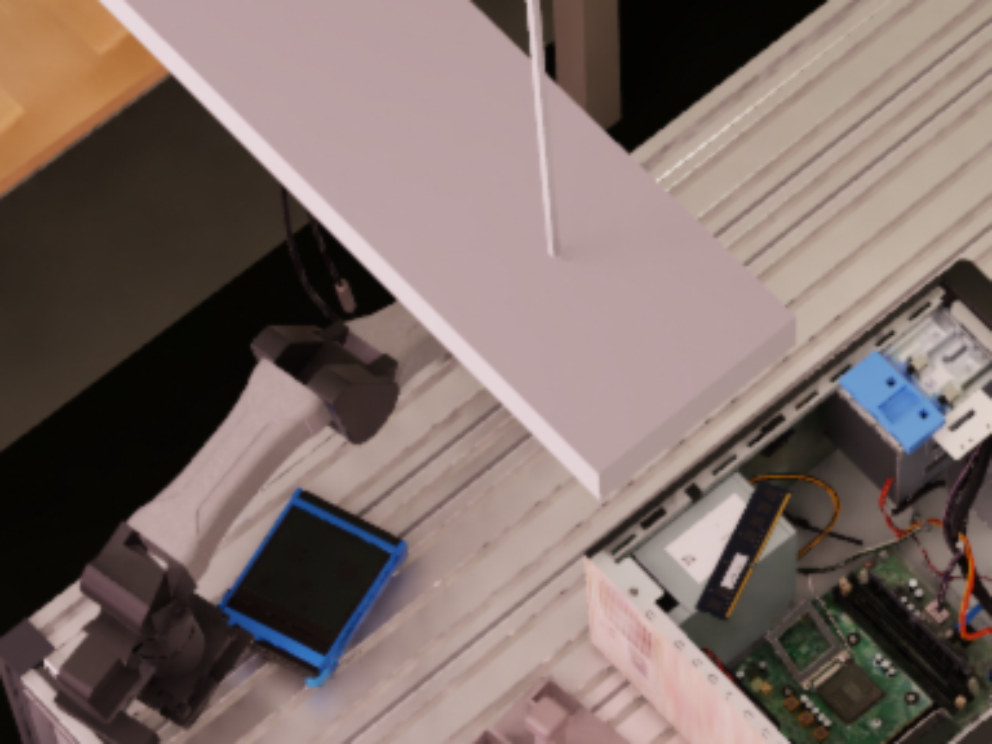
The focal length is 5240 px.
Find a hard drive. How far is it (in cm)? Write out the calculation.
Pixel: (344, 569)
Opposite edges: (264, 658), (354, 514)
Size in the image = sqrt((354 - 264)**2 + (658 - 514)**2) = 170 px
True size ~ 15.1 cm
Depth = focal length * true size / size in the image = 5240 * 15.1 / 170 = 465.4 cm
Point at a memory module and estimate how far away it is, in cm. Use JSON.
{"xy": [722, 582], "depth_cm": 440.0}
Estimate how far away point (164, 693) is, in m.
4.422
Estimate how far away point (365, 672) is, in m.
4.535
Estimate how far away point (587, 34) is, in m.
5.528
